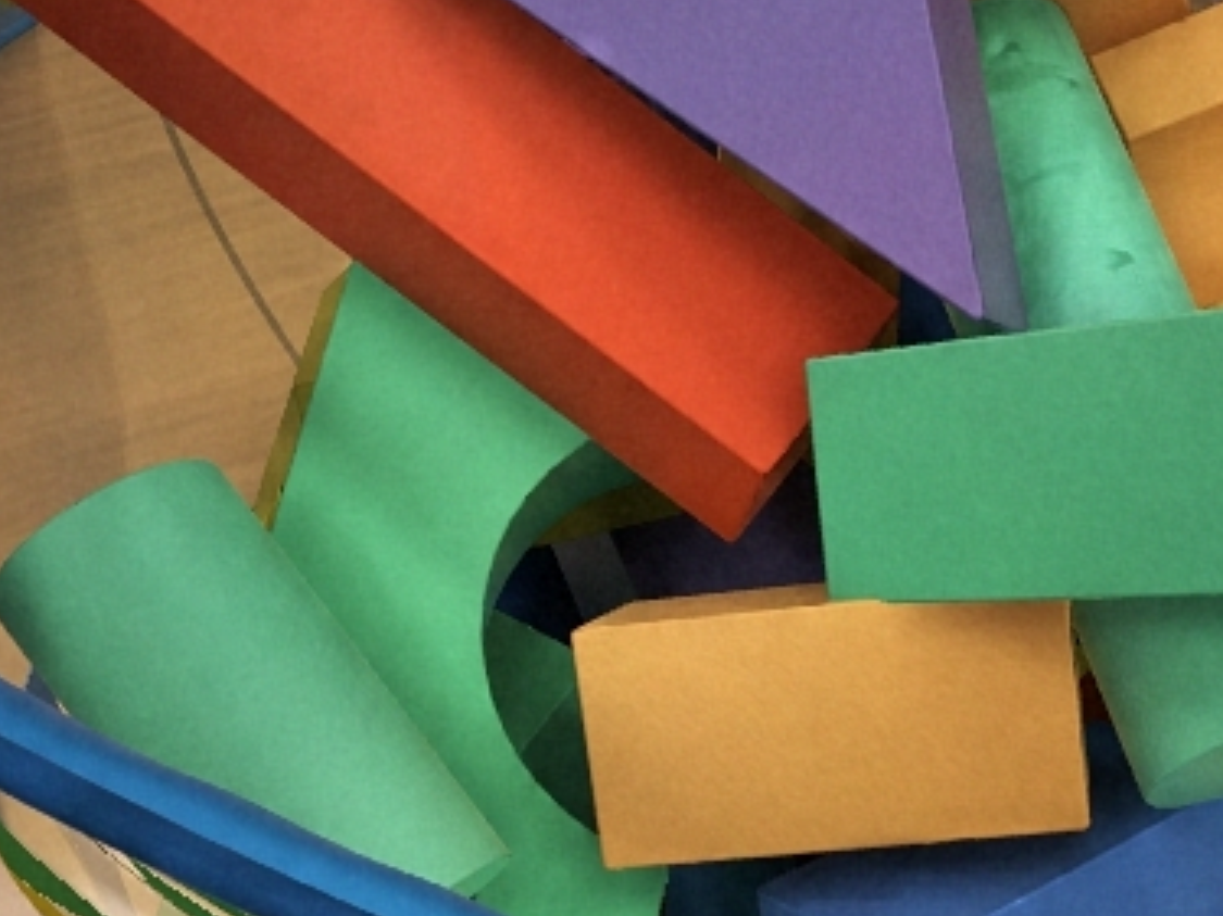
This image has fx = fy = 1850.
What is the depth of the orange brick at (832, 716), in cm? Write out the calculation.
Physical span ≈ 7.4 cm
Edges: (584, 737), (1079, 696)
Span in pixels = √((1079 − 584)² + (737 − 696)²) = 497 px
Distance from the camera = focal length × physical span ÷ span in pixels = 1850 × 7.4 ÷ 497 = 27.5 cm
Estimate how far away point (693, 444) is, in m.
0.278
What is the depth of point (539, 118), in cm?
27.4
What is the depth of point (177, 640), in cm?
25.0
